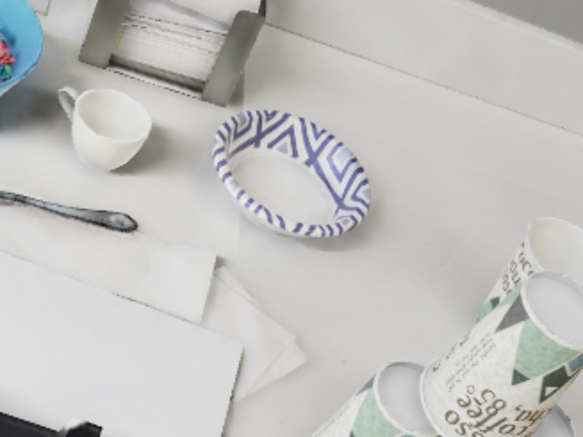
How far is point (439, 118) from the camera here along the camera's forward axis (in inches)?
45.08

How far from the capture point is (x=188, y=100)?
99.4 cm

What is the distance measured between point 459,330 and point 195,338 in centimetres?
25.9

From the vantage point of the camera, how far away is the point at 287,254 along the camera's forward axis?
90.5 cm

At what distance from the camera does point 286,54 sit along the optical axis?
1110 mm

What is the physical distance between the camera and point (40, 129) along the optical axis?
2.926ft

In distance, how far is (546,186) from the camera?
1.139 m

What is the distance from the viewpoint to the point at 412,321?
2.976ft

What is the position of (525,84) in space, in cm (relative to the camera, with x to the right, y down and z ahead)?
(27.1, -15.5, 119.2)

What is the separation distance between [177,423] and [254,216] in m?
0.229

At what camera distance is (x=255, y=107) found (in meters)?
1.027

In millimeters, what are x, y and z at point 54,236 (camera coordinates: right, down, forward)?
(-180, 14, 815)

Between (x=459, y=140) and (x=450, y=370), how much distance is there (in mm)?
505

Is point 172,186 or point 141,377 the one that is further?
point 172,186

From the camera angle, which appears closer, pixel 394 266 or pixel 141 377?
pixel 141 377

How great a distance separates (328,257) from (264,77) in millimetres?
237
